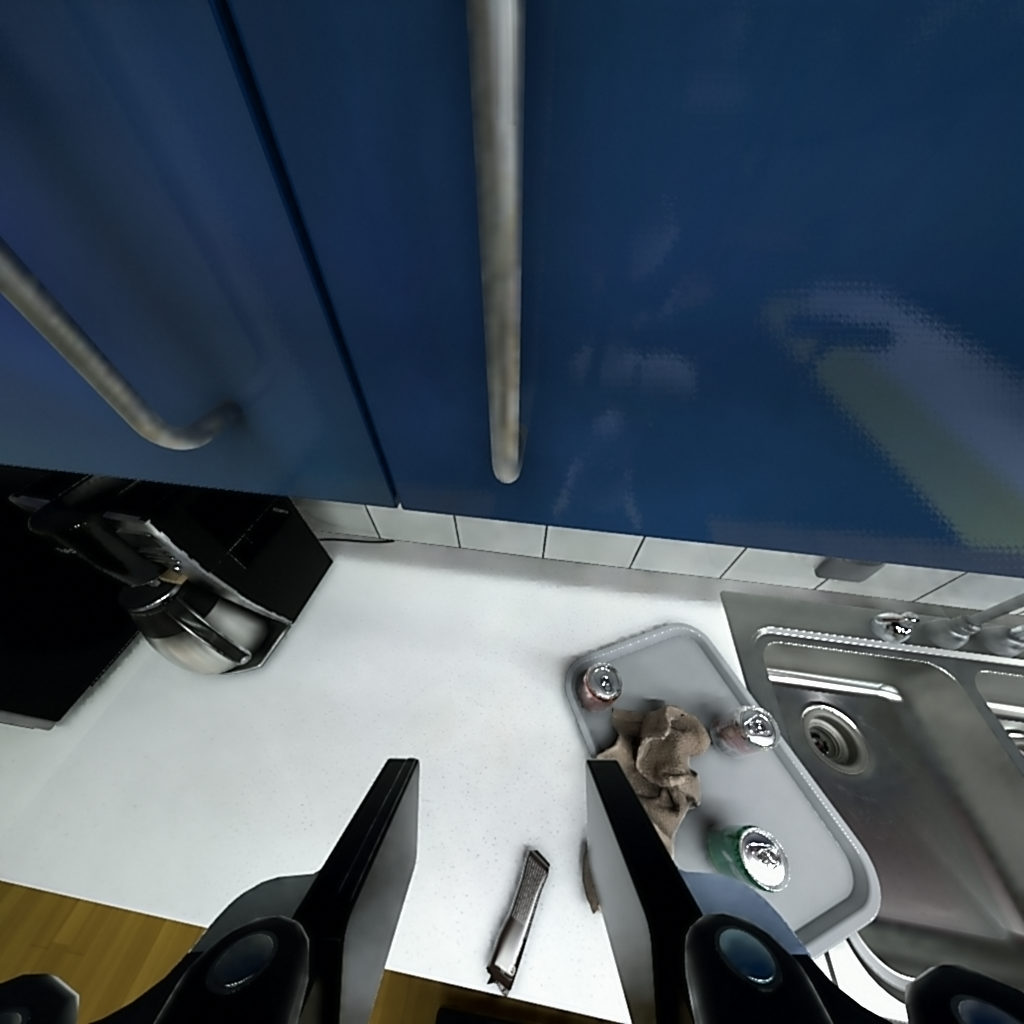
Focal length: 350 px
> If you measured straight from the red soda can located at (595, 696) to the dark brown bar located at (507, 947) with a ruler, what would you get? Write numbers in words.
Three hundred two millimetres
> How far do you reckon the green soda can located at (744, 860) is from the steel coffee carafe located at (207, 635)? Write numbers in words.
Seven hundred eighty-eight millimetres
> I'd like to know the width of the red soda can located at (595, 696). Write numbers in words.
Fifty-eight millimetres
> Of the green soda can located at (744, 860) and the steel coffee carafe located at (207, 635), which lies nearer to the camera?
The green soda can
